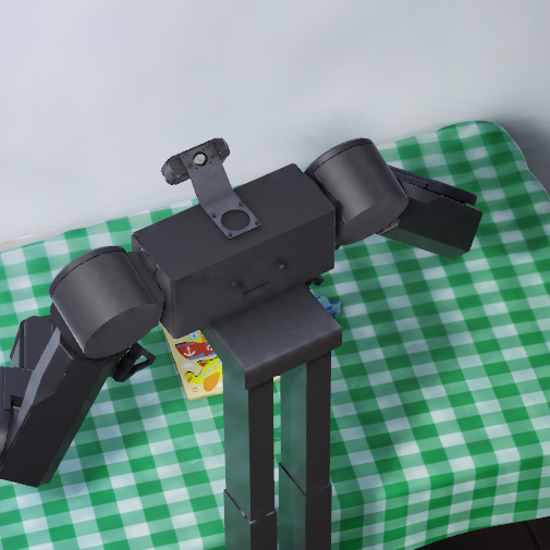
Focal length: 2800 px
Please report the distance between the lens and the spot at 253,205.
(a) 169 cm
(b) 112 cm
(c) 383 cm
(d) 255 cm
c
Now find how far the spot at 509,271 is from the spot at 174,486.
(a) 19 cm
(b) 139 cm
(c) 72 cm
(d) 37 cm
c
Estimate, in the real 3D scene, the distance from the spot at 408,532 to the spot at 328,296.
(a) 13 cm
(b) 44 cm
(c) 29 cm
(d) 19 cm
b
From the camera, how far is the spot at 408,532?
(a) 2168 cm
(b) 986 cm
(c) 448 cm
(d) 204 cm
c
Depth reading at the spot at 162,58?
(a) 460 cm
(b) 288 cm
a
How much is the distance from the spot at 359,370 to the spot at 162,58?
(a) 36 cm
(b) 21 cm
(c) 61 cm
c
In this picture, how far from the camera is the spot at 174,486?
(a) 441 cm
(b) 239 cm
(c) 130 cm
a
